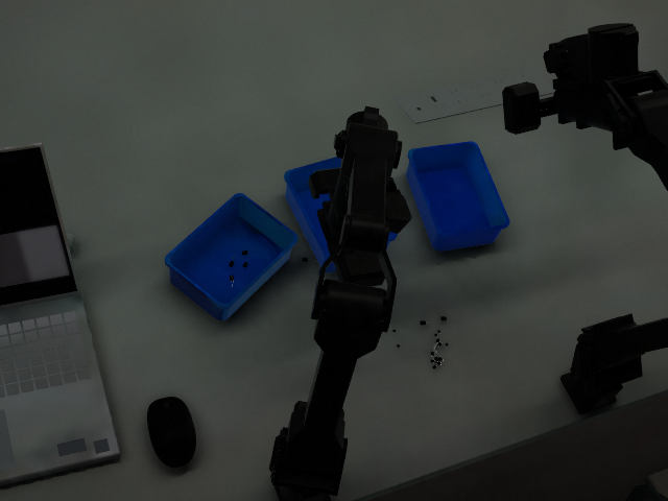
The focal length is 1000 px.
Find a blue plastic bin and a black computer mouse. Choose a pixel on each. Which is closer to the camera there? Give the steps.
Blue plastic bin: pixel (469, 191), depth ≈ 165.3 cm
Black computer mouse: pixel (168, 440), depth ≈ 131.0 cm
Depths: 131.0 < 165.3
Answer: black computer mouse
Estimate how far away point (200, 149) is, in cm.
161.8
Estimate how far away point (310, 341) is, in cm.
146.4
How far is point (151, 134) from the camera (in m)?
1.620
